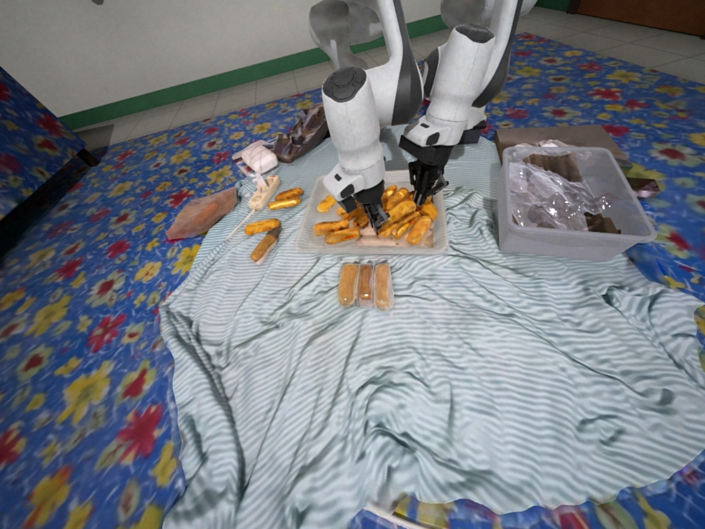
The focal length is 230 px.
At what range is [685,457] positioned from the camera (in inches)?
14.28

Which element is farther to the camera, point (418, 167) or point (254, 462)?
point (418, 167)

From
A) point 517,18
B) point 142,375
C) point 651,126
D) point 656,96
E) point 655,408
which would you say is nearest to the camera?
point 655,408

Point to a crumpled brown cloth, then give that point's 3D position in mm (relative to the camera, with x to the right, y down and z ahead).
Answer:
[307, 127], at (-200, -608, 1007)

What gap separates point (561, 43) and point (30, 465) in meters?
2.771

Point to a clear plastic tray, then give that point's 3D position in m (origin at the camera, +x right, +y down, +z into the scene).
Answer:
(318, 246), at (-0.110, -0.059, 0.730)

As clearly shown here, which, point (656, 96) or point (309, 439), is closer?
point (309, 439)

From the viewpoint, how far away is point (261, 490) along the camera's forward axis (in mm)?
403

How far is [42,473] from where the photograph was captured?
0.491 metres

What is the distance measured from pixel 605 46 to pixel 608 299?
169.1cm

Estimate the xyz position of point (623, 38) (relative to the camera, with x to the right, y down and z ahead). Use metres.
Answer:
(1.513, -1.259, 1.269)

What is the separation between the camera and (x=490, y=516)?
36.4 cm

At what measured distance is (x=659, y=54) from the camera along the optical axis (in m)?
1.115

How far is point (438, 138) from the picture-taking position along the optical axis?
1.554 ft

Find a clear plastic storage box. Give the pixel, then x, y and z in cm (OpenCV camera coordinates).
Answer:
(597, 171), at (69.2, -26.1, 64.0)

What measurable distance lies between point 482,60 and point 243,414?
32.24 inches

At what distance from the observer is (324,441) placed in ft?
1.408

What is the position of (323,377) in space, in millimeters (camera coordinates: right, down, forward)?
(-65, 251, 504)

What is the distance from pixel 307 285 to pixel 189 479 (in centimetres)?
44.4

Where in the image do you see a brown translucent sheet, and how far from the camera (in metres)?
(208, 206), 0.878 metres

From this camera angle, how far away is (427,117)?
0.485 m

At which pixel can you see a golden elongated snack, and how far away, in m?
(353, 233), 0.704 m
